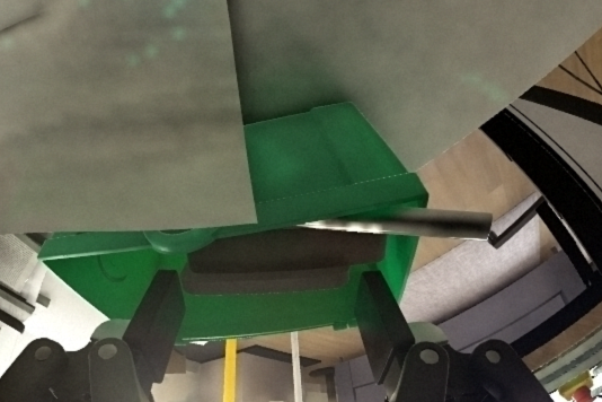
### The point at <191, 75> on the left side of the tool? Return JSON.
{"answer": true}

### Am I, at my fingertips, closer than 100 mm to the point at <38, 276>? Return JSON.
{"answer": false}

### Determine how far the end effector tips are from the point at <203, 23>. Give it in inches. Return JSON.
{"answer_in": 4}

